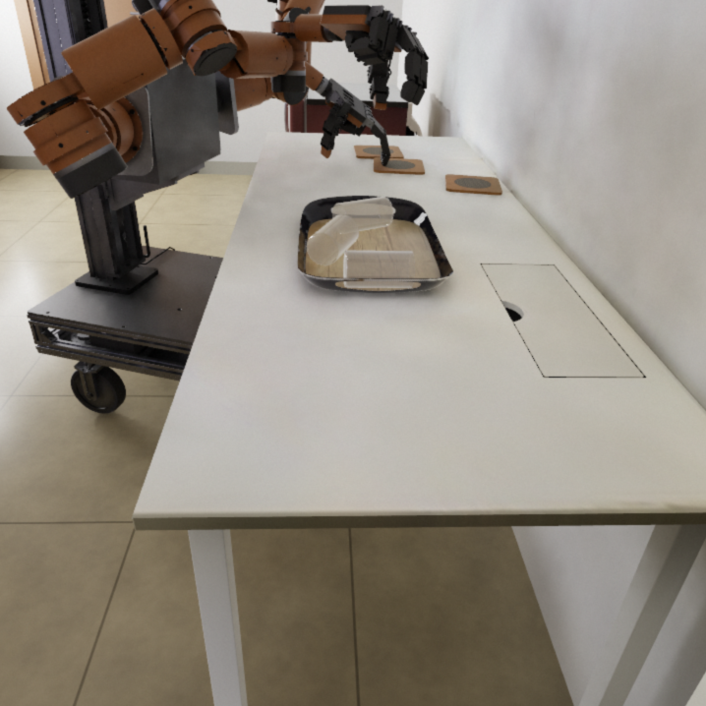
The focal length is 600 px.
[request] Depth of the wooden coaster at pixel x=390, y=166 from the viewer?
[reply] 1.77 m.
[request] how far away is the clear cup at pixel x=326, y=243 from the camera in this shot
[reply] 1.11 m.
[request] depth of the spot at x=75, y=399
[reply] 2.00 m.
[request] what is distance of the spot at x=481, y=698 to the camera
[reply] 1.21 m.
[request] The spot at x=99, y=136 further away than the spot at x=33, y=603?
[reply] No.
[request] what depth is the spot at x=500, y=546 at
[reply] 1.54 m.
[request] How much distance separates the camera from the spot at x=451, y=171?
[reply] 1.77 m.
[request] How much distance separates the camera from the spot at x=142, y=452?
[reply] 1.79 m.
